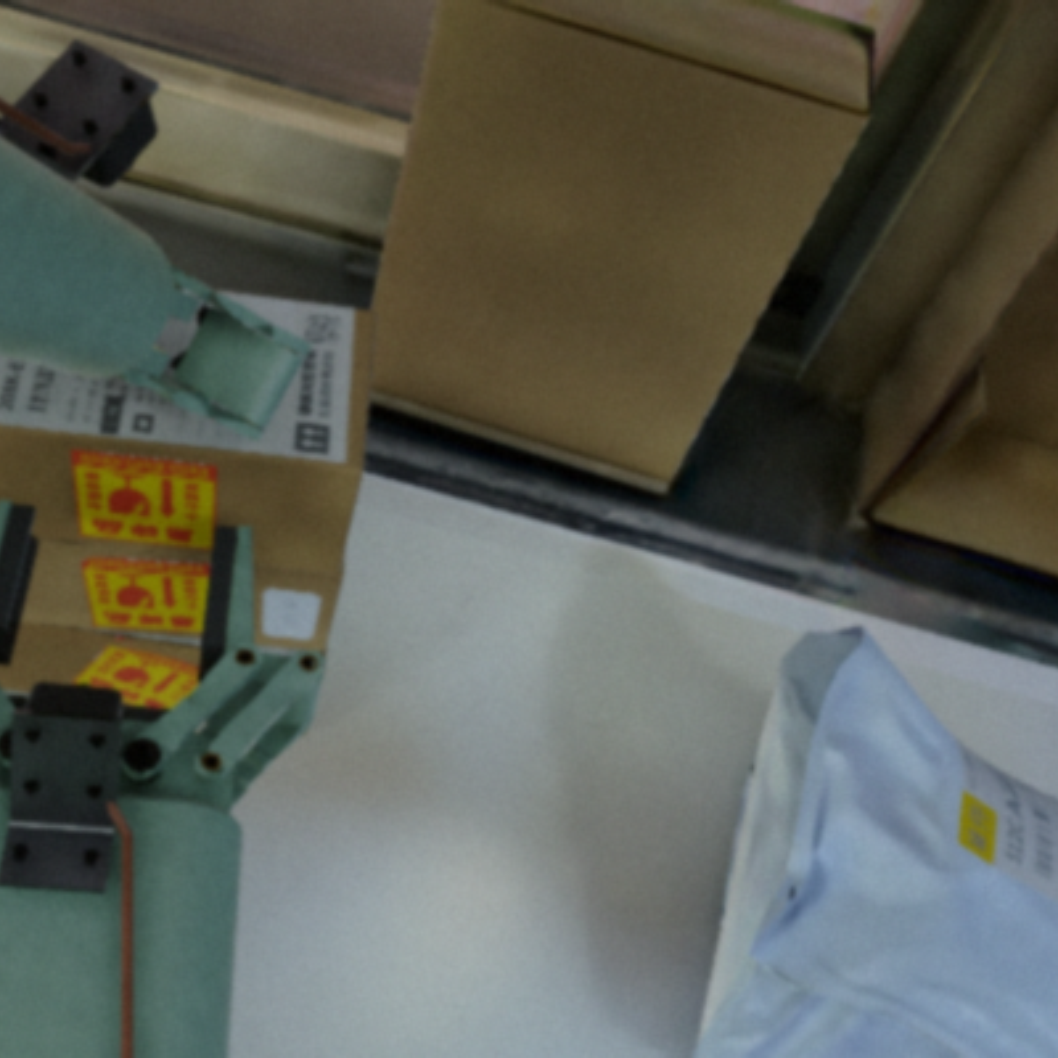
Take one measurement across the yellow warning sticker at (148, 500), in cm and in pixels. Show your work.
Real size ≈ 4.9 cm
Edge pixels: (74, 492), (216, 508)
Apparent size = sqrt((216 - 74)^2 + (508 - 492)^2) = 143 px
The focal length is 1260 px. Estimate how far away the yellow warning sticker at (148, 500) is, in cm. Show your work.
Depth = focal length * real size / apparent size = 1260 * 4.9 / 143 = 43.2 cm
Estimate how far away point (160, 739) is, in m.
0.363
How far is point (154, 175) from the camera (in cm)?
72.0
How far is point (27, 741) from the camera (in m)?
0.320
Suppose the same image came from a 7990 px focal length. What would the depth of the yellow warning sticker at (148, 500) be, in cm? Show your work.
Depth = focal length * real size / apparent size = 7990 * 4.9 / 143 = 273.8 cm
